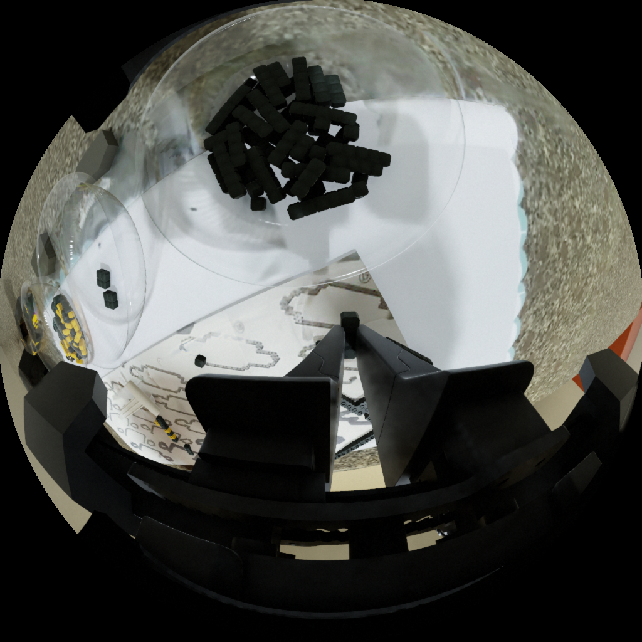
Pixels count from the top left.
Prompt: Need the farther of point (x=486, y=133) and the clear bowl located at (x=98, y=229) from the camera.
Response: The clear bowl located at (x=98, y=229), it's more distant.

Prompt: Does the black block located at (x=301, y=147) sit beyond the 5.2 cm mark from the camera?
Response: Yep

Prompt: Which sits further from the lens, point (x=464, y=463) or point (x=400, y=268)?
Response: Point (x=400, y=268) is more distant.

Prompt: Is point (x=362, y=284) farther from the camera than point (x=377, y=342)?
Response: Yep

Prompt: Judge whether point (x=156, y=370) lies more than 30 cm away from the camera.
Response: Nope

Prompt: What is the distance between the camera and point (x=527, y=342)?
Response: Estimated at 17.5 cm.

